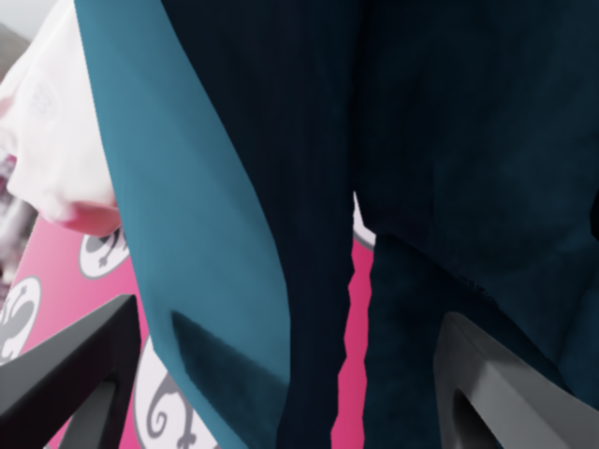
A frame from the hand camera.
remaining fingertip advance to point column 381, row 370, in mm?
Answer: 71 mm
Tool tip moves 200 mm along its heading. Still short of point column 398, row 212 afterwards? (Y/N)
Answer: N
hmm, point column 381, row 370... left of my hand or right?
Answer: Right
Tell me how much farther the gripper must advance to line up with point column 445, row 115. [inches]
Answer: 4.2 in
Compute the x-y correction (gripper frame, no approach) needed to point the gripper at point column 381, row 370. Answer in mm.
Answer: Right by 32 mm and down by 84 mm
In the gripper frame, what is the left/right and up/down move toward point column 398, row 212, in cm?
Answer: Right by 4.0 cm and down by 3.8 cm
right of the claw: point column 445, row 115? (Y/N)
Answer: Y
